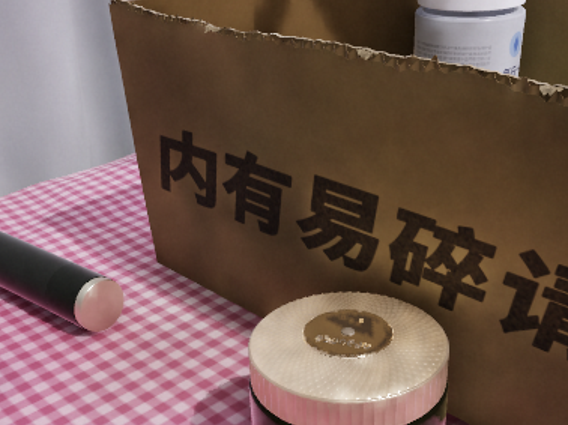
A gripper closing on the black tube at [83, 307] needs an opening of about 0.029 meters.
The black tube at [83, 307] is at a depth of 0.281 meters.
